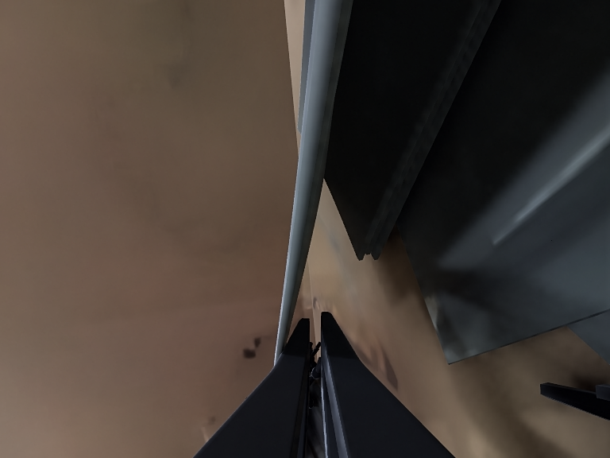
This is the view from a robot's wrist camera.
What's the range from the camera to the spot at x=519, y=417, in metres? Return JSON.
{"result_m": 0.10}
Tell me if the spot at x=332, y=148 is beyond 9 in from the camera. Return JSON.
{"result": false}
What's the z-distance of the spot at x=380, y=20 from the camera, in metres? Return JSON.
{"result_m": 0.11}
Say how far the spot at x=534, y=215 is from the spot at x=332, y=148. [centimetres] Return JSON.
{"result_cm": 12}
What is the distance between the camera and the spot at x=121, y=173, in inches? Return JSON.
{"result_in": 11}
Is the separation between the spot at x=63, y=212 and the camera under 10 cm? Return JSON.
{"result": false}
